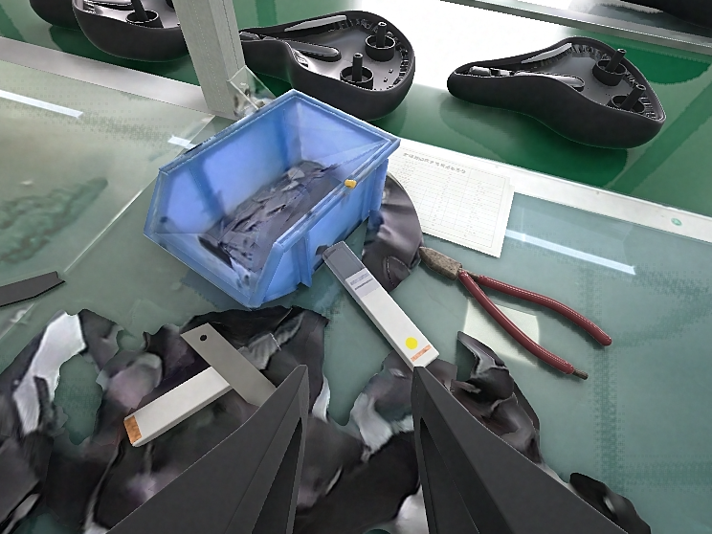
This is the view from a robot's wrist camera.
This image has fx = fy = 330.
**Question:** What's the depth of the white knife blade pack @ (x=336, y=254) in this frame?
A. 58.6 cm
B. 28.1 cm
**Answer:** B

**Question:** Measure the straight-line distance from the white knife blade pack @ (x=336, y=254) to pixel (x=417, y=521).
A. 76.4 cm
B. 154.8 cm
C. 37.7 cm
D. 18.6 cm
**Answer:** D

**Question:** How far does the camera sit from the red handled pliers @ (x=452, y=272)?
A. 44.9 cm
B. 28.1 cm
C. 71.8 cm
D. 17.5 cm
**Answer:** B

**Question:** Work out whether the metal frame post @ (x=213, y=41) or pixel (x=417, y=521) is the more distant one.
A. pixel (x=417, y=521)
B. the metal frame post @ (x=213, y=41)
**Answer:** B

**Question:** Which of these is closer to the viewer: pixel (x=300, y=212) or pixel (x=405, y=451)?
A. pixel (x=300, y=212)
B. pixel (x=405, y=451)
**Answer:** B

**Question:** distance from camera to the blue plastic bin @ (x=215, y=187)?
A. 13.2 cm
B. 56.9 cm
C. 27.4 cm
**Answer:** C

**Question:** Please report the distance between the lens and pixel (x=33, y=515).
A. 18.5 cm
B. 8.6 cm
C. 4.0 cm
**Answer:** A

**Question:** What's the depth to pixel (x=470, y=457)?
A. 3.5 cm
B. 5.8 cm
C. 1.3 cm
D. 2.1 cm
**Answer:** B

